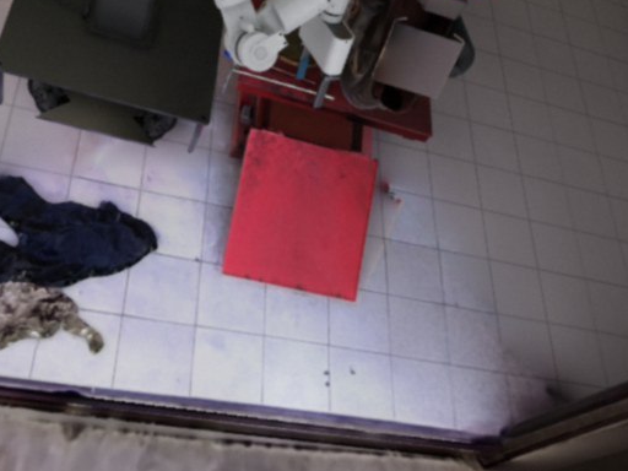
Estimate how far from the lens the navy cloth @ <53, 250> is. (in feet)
6
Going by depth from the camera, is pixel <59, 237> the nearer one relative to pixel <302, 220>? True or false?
True.
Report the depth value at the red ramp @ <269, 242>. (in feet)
7
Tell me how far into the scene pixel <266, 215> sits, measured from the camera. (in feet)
7
